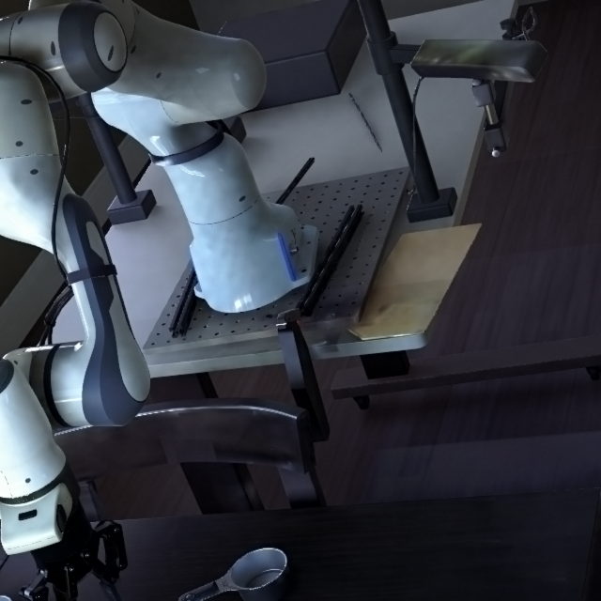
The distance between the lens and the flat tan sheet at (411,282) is 2.25 m.
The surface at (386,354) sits 3.49 m from the camera.
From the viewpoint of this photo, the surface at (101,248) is 1.77 m away.
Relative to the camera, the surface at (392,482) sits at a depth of 3.34 m.
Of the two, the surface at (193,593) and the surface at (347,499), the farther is the surface at (347,499).
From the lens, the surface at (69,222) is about 1.74 m away.
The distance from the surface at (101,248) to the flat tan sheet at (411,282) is 0.61 m.
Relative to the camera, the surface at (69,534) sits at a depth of 1.77 m.
